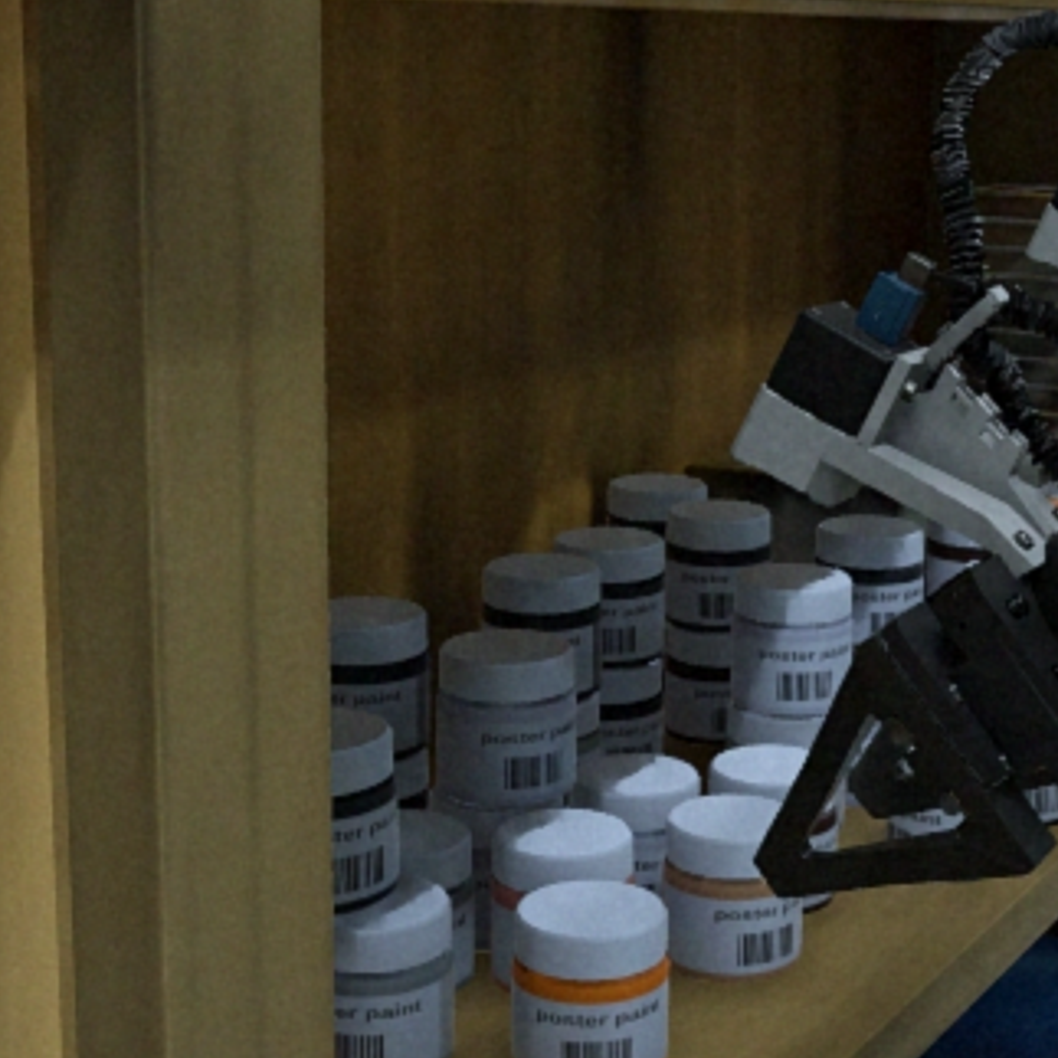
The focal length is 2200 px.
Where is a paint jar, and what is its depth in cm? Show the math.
Position in the image: (473, 768)
Edges: (436, 748), (575, 748)
Apparent span = 575 - 436 = 139 px
Real span ~ 4.8 cm
Depth = focal length * real span / apparent span = 2200 * 4.8 / 139 = 76.0 cm
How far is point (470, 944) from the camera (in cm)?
72.8
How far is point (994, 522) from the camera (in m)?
0.552
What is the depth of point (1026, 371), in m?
1.264
